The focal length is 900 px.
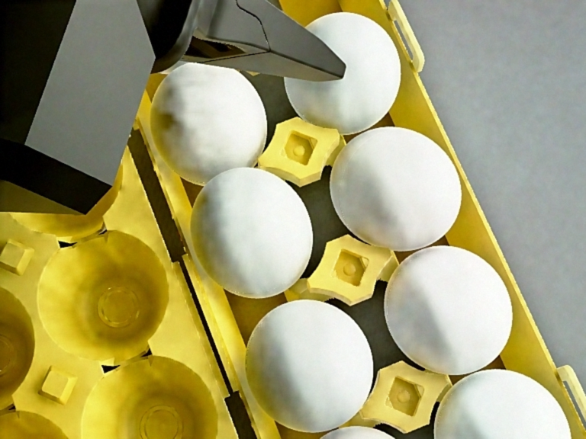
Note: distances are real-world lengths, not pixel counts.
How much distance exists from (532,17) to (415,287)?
0.13 meters

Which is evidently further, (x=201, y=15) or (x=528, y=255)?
(x=528, y=255)

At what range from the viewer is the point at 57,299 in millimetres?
297

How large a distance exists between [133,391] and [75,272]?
44 millimetres

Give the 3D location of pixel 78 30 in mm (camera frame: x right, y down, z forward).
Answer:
(-37, -32, 154)

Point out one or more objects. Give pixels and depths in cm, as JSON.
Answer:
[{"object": "white egg", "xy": [302, 351], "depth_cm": 25.8}]

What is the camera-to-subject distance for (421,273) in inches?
10.72

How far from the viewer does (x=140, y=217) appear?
29.0 centimetres

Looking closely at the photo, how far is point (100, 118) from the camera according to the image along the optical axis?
15.7 centimetres

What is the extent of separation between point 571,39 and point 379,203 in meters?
0.12

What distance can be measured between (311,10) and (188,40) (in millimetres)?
176

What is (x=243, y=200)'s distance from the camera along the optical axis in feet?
0.88

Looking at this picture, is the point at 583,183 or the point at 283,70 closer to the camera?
the point at 283,70

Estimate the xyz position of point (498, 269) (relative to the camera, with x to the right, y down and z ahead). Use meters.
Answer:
(0.066, 0.016, 0.288)

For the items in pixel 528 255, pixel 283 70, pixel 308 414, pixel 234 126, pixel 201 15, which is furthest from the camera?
pixel 528 255

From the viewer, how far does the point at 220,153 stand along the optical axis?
285 millimetres

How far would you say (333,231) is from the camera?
1.060ft

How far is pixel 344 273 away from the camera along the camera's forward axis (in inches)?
11.34
